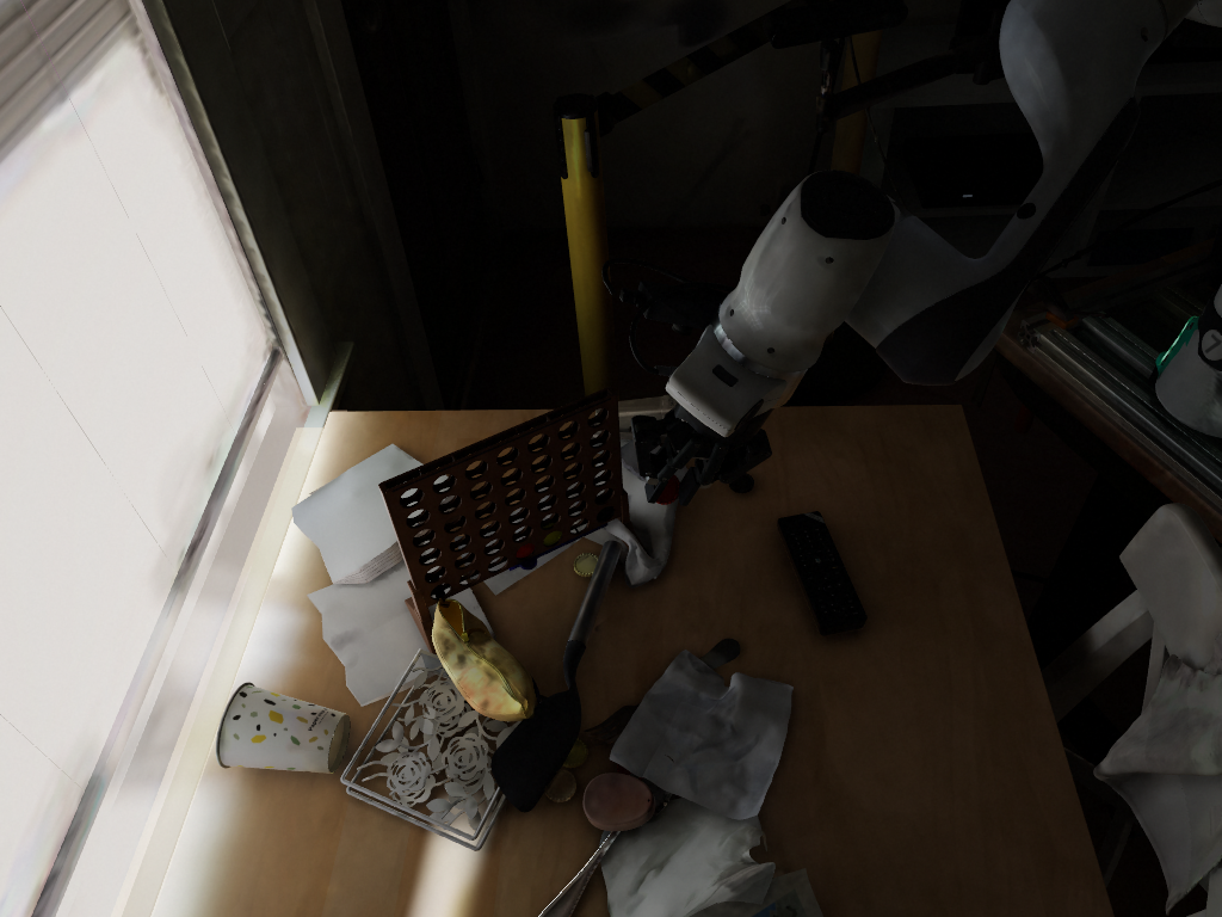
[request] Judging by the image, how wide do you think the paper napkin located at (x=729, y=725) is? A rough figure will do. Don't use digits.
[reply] Six inches.
